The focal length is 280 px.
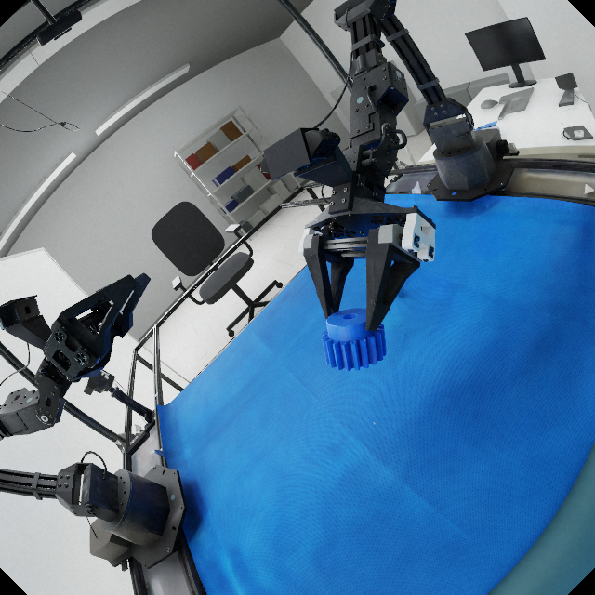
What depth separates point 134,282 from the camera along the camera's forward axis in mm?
237

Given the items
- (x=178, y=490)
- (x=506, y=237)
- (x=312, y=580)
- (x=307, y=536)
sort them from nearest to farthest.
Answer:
(x=312, y=580)
(x=307, y=536)
(x=178, y=490)
(x=506, y=237)

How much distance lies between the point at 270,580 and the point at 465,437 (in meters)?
0.293

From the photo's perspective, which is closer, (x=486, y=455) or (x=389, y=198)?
(x=486, y=455)

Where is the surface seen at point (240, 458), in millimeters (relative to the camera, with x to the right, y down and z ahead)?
(-94, 264, 394)

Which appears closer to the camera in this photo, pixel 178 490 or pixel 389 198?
pixel 178 490

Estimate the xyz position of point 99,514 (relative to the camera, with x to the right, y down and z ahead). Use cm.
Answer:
(-30.4, 33.2, 25.1)

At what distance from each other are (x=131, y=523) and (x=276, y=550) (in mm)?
228

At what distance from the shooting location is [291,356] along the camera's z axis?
1.671 feet

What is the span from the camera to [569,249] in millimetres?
273

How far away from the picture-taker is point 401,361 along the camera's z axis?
36.1 cm

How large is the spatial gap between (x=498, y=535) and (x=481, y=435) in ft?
0.371

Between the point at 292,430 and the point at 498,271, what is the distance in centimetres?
40.1

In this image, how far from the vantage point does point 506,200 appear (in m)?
0.412

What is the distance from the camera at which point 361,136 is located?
0.279 m

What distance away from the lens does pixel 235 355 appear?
627 millimetres

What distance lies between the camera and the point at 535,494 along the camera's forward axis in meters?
0.142

